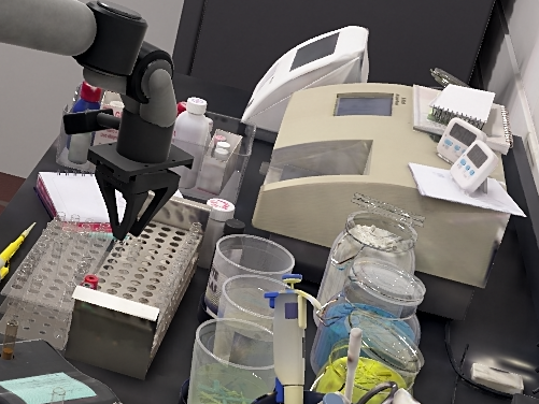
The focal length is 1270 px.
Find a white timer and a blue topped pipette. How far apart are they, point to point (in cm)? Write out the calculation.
White timer: at (471, 168), depth ≈ 166.2 cm
Blue topped pipette: at (293, 356), depth ≈ 121.1 cm
Difference across the image ≈ 33.0 cm
Depth difference = 166.2 - 121.1 = 45.1 cm
Total distance = √(difference across the image² + depth difference²) = √(33.0² + 45.1²) = 55.9 cm
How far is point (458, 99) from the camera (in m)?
1.924
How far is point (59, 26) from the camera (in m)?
1.179
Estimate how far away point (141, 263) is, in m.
1.560
